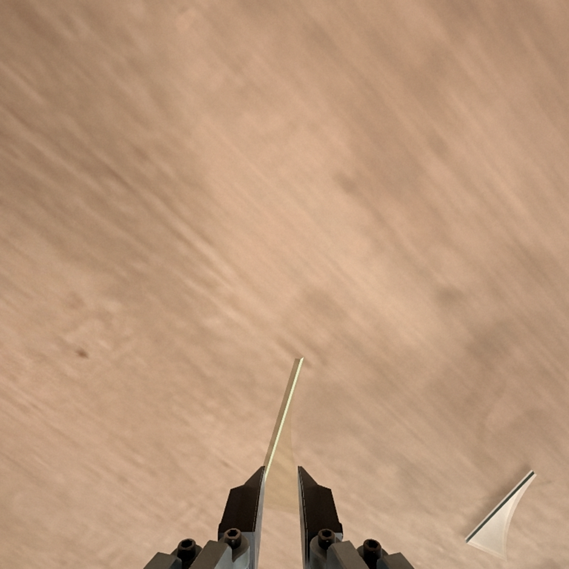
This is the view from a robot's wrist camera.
Compared with the fingertips, the small clear glass triangle at x=495, y=542 sits off to the side by 15.2 centimetres to the right.
The forward distance from the fingertips along the approach axis to the small clear glass triangle at x=495, y=542 is 7.9 centimetres.
